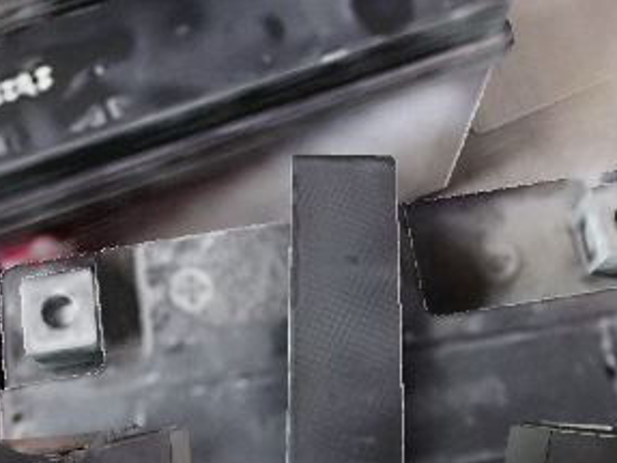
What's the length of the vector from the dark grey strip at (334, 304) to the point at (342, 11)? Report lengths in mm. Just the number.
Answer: 54
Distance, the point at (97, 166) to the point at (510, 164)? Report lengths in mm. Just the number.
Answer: 121
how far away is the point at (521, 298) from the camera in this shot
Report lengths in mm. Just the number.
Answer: 174
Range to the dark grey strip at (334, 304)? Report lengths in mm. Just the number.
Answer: 155
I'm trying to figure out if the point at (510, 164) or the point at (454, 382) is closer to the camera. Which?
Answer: point at (454, 382)
